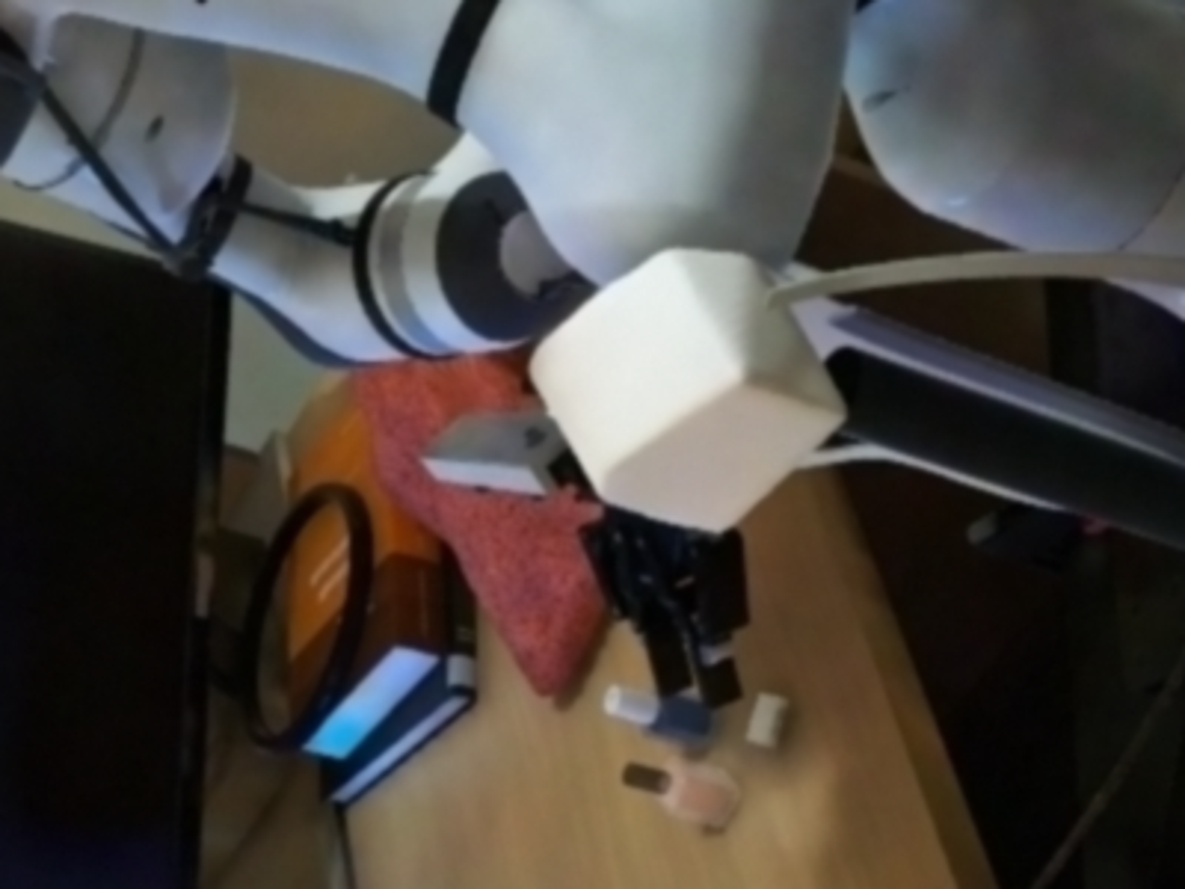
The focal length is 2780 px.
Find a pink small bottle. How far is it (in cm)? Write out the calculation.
Position in the image: (709, 801)
Edge pixels: (622, 772), (737, 802)
Span in the image = sqrt((737 - 622)**2 + (802 - 772)**2) = 119 px
Actual span ~ 7.0 cm
Depth = focal length * actual span / span in the image = 2780 * 7.0 / 119 = 163.5 cm
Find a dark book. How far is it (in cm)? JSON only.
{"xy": [377, 760], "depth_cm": 198.8}
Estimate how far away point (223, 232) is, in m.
1.43
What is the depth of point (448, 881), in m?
1.87
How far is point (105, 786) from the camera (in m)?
1.87
